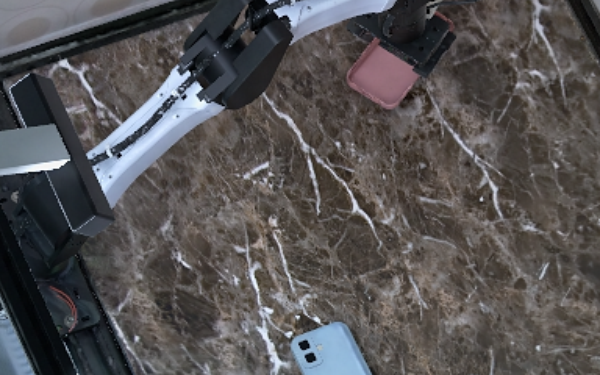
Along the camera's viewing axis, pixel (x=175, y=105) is 4.30 metres out.
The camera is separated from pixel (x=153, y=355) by 4.43 metres.
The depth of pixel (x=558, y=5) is 4.71 metres.
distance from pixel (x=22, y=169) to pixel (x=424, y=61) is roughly 1.15 metres
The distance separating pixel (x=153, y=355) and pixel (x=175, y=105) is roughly 0.32 metres.
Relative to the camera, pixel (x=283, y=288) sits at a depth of 4.49 metres.
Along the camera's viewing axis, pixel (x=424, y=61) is 4.53 metres out.
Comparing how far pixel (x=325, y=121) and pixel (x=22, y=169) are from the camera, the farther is pixel (x=325, y=121).
